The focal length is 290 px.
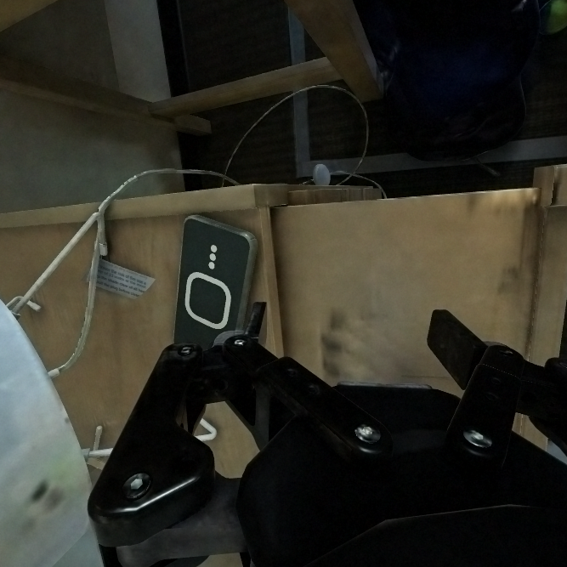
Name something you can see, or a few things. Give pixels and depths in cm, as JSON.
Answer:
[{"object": "tennis ball", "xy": [563, 11], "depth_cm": 55.8}]

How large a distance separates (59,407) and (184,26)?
121.8 cm

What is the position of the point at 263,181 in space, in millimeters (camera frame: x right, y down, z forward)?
(-67, -357, 1006)

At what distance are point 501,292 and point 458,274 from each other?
31mm

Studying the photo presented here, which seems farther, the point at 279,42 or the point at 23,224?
the point at 279,42

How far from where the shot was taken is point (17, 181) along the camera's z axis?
24.31 inches

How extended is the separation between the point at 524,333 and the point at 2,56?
868mm

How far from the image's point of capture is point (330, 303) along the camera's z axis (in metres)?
0.28

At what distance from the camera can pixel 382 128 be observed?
2.651 ft

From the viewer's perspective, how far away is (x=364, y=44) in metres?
0.52

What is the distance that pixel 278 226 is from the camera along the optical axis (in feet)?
0.91

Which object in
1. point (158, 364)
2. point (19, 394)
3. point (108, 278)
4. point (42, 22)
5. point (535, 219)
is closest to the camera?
point (158, 364)

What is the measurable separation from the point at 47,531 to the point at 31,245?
0.32m

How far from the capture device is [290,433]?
78 mm

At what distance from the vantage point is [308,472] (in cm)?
6.8

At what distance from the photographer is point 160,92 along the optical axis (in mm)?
916

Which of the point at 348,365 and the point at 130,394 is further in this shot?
the point at 130,394

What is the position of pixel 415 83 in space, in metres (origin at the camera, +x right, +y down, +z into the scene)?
(0.292, -0.442, 0.621)
